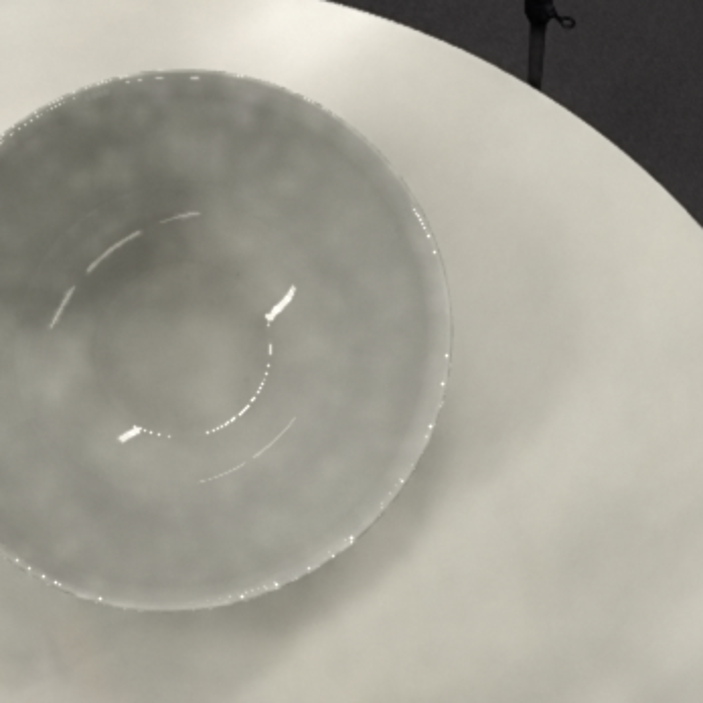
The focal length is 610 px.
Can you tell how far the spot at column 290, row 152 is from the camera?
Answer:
That's 0.185 meters.
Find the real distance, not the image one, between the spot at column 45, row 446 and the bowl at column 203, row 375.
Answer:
They're about 0.065 meters apart.
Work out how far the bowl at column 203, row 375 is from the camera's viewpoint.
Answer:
Around 0.224 meters.
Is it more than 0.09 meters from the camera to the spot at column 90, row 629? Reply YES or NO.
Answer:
YES
